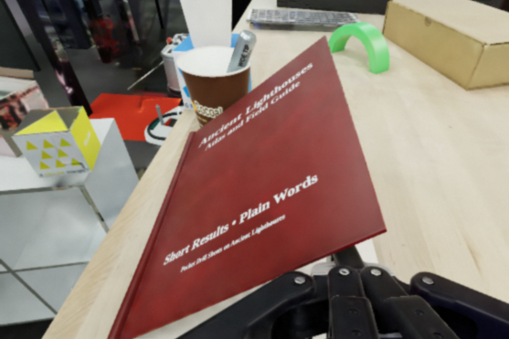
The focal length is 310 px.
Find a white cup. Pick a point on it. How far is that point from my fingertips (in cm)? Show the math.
Where the fingertips would meet: at (337, 251), depth ~ 16.7 cm
White cup: at (207, 21), depth ~ 40.0 cm
Ahead = object depth - fingertip depth = 40.0 - 16.7 = 23.3 cm
Right of the fingertips ~ -13.4 cm
Down from the fingertips ~ -24.2 cm
Total distance = sqrt(ahead**2 + right**2 + down**2) = sqrt(23.3**2 + (-13.4)**2 + (-24.2)**2) = 36.2 cm
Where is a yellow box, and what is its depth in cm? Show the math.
Pixel: (47, 145)
Edge pixels: (51, 108), (59, 175)
Size in the image = sqrt((59 - 51)**2 + (175 - 108)**2) = 67 px
True size ~ 16.2 cm
Distance from the camera = focal length * true size / size in the image = 310 * 16.2 / 67 = 75.0 cm
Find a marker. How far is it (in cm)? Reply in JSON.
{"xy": [238, 57], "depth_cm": 35.9}
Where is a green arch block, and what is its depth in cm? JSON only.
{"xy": [376, 40], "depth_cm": 60.6}
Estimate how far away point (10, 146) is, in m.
0.761
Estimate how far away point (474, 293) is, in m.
0.108
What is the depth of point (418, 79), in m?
0.609
